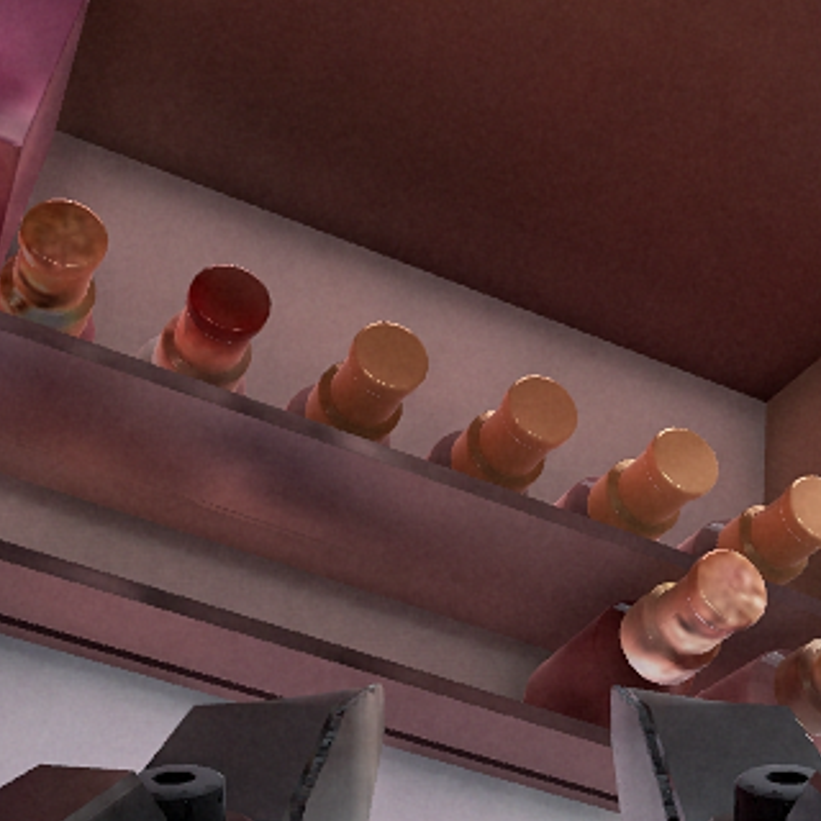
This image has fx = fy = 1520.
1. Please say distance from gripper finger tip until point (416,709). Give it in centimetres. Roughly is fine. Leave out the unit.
10
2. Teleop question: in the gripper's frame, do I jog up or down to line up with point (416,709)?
down
